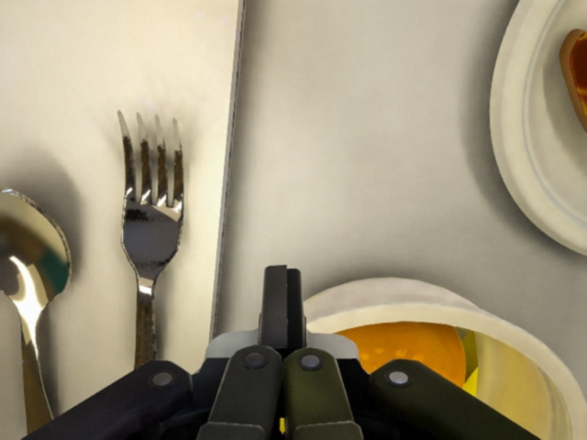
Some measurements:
Q: Distance of point (412, 390) from the lens? In centimeters, please. Return JSON.
A: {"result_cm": 12}
Q: Which of point (32, 19) and the silver fork seen at (155, 225) is the camera farther from? Return JSON.
A: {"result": "silver fork seen at (155, 225)"}
Q: Is the silver utensil seen at (22, 263) set back farther from the camera than point (223, 411)? Return JSON.
A: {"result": true}
Q: Tell me if point (427, 74) is farther away than point (213, 405). Return JSON.
A: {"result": true}
Q: Quick sanity check: point (274, 136) more than 50 cm out from the camera? Return JSON.
A: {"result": false}
Q: Estimate the distance from the camera to point (123, 252). In centimeters, please. Return JSON.
A: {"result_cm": 25}
